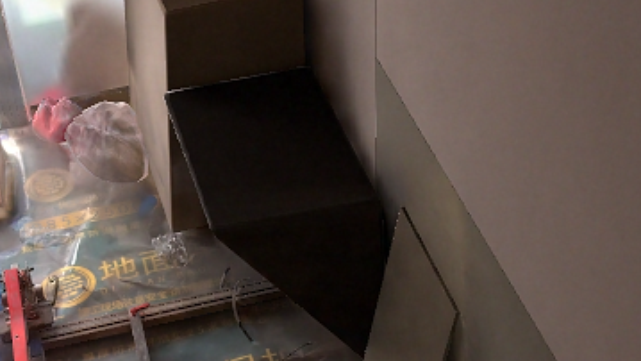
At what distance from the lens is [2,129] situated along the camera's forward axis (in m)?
4.180

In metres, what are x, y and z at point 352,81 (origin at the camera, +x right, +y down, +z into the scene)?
(0.085, -0.263, 3.180)

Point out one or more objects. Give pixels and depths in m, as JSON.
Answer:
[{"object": "black angular box", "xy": [297, 192], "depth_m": 3.075}]

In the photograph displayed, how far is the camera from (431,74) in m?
2.521

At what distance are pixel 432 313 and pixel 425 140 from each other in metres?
0.425

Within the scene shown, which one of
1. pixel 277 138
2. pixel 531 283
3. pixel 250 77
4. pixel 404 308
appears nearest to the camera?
pixel 531 283

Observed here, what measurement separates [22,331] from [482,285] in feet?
4.233

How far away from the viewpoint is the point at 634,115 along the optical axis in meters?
1.689

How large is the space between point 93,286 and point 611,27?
2.245 m

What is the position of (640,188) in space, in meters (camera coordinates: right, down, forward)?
(0.450, 0.011, 1.725)

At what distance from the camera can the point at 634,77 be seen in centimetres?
166.4

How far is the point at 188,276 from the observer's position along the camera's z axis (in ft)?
11.888

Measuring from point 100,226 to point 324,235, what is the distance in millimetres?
1026

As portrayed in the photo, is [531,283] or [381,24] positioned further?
[381,24]

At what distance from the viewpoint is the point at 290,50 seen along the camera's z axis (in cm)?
346.8

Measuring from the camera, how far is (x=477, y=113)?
2301mm

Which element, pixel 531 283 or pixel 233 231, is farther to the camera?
pixel 233 231

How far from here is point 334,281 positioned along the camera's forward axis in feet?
10.356
